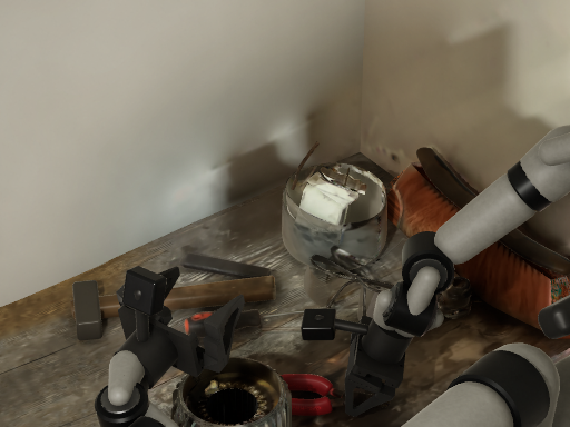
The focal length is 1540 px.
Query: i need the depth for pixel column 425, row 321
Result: Maybe 6.2 feet.
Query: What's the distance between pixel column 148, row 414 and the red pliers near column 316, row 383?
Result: Roughly 1.5 feet in a straight line.
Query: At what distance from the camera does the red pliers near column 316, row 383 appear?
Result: It's 6.8 feet away.
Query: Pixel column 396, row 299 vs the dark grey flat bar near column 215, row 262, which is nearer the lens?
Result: It looks like pixel column 396, row 299 is nearer.
